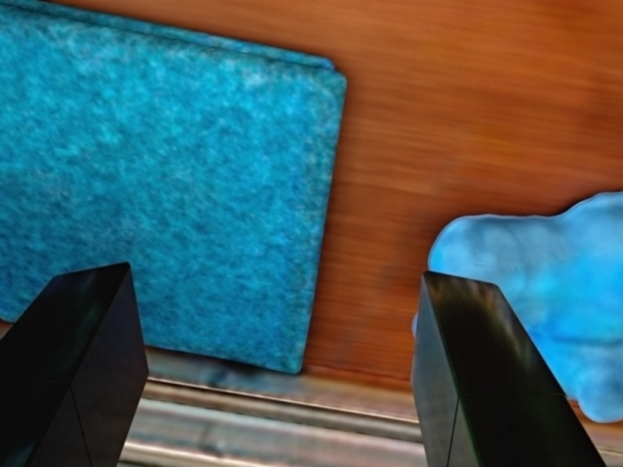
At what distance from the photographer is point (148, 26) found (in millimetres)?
163

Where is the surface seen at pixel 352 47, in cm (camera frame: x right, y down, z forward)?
(0.9, -4.1, 16.4)

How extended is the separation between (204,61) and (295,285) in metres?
0.069

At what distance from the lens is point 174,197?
0.615 ft

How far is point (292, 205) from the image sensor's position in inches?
7.31

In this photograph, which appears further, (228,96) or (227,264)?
(227,264)

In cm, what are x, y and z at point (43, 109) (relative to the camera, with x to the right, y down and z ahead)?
(-6.3, -2.9, 17.5)

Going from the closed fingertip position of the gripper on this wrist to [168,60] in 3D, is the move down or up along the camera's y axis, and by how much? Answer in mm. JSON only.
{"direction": "up", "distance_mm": 51}

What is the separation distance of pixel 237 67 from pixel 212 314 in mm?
81

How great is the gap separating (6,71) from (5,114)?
12 millimetres

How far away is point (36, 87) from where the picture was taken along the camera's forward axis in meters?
0.171

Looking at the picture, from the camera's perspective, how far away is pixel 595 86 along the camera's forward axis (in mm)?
163

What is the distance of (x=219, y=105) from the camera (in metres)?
0.168

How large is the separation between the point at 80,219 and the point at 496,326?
0.127 m

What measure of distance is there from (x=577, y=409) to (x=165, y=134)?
15.3cm

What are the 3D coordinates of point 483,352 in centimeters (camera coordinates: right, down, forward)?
(2.3, 1.6, 10.2)

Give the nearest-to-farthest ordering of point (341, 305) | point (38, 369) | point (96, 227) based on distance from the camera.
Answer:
point (38, 369), point (96, 227), point (341, 305)

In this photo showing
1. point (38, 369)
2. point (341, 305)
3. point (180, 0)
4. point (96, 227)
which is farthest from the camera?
point (341, 305)

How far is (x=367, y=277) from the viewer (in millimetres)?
209

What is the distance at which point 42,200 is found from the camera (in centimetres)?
19.4

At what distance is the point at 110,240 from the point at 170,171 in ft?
0.102

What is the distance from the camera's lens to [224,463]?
0.210 meters

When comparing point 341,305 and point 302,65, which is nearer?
point 302,65

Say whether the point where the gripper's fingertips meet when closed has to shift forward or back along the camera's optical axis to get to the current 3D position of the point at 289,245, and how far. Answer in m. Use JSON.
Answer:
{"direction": "forward", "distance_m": 0.067}

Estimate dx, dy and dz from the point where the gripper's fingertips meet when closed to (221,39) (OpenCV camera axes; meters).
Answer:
(-0.014, -0.056, 0.036)

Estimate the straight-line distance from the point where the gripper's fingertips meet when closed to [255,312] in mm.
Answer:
86

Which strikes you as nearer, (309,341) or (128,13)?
(128,13)
